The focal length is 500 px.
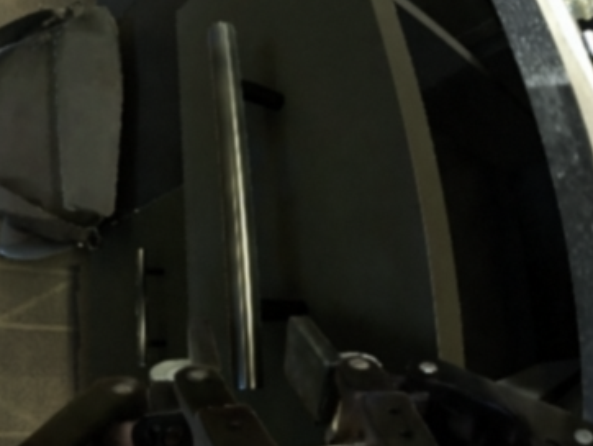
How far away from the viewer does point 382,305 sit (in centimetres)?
17.7

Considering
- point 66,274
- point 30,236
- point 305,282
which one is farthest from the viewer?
point 66,274

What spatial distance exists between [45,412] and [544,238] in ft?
2.761

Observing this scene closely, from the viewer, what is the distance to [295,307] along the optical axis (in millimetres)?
196

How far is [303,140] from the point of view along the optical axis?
0.214 meters

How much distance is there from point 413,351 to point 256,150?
120 mm

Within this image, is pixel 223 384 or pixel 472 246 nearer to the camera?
pixel 223 384

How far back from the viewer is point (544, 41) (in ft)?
1.035

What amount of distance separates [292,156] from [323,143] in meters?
0.018

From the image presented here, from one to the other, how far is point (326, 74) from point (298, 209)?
0.192 feet

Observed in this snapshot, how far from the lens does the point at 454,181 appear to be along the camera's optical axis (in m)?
0.485

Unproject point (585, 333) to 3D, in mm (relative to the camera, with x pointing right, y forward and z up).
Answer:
(188, 280, -68)

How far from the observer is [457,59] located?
359mm

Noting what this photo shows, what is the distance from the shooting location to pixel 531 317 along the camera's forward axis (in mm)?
589

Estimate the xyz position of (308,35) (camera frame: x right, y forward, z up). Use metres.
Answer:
(0.008, 0.218, 0.084)

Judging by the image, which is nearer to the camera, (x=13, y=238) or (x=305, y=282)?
(x=305, y=282)

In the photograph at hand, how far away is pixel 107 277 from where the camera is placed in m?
0.758
